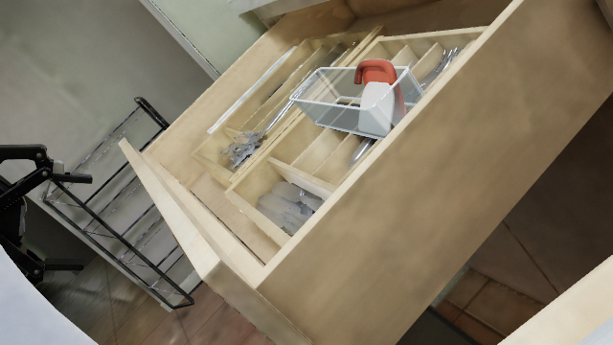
Query: Give me the depth of the point at column 303, row 198.
Result: 64.7 cm
Query: Quick check: how far is the point at column 500, row 188 from the metal utensil @ column 290, row 193?
Result: 28.2 cm
Query: Find the depth of the metal utensil @ column 290, row 193.
Result: 68.3 cm
Query: What's the distance from my viewpoint to the point at column 500, row 188?
Result: 47.2 cm
Query: the point at column 475, row 225 or the point at column 165, row 145 nearer to camera
Result: the point at column 475, row 225
Query: Can you tell how far the point at column 306, row 73 is from the camera?
Result: 100.8 cm
Query: whether the point at column 421, row 234 is farther from the viewer than the point at column 283, row 200
Result: no
Query: The point at column 303, row 198 is how far from the point at column 475, row 225?
Result: 23.2 cm
